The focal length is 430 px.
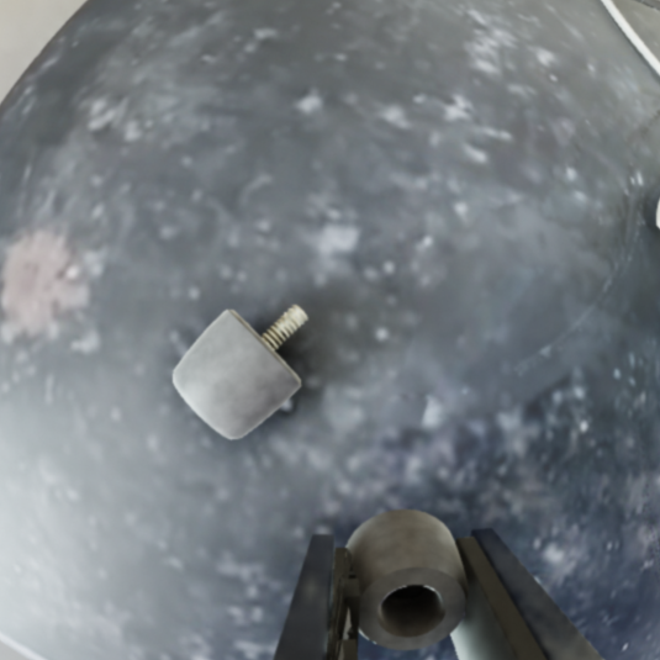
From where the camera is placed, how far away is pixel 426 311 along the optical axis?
0.315ft

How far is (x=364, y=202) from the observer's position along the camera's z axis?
10.0 cm

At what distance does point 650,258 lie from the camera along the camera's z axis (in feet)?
0.347

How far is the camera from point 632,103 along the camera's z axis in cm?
11.7

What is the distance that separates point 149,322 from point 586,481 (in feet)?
0.376

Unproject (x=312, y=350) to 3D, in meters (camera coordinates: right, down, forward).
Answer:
(-0.004, 0.005, 0.092)

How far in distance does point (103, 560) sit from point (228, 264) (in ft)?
0.247

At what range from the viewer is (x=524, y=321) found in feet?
0.321

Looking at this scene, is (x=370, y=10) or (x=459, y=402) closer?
(x=459, y=402)

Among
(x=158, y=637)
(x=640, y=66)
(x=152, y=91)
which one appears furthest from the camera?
(x=640, y=66)

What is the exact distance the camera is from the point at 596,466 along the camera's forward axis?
0.303 feet

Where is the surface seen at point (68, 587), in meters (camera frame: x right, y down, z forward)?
(-0.064, 0.061, 0.076)

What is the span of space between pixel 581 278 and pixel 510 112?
0.055 metres

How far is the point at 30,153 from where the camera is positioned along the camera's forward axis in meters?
0.095

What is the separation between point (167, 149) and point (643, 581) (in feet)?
0.600

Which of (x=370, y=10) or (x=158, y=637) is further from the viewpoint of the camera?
(x=370, y=10)

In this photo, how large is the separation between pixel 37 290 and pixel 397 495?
99 mm

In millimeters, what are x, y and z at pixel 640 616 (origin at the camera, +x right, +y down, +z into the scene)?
(95, 88, 84)

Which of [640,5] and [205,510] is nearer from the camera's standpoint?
[205,510]

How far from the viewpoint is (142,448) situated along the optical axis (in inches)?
3.34

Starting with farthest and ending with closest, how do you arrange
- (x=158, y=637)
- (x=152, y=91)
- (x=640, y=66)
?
(x=640, y=66) → (x=152, y=91) → (x=158, y=637)

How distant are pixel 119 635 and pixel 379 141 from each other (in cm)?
14.1

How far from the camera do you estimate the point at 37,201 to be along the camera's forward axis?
3.66 inches
